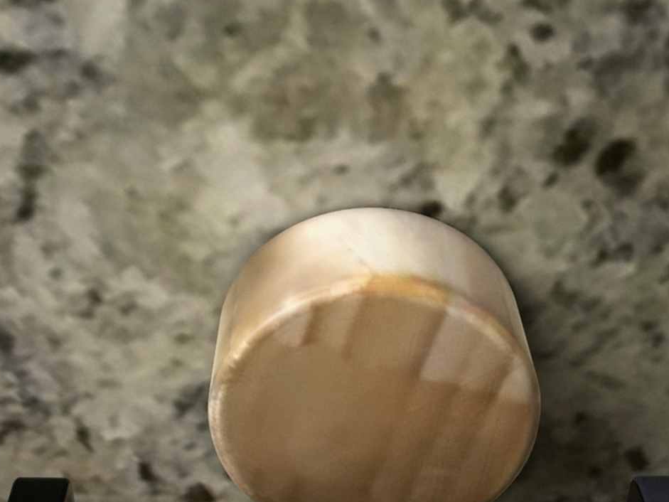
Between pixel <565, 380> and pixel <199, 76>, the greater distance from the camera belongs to pixel <565, 380>.
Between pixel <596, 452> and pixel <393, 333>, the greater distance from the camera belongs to pixel <596, 452>.
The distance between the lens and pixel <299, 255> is 16 centimeters.
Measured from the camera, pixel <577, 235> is 17 centimeters away.
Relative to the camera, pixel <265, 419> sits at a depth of 16 centimeters.
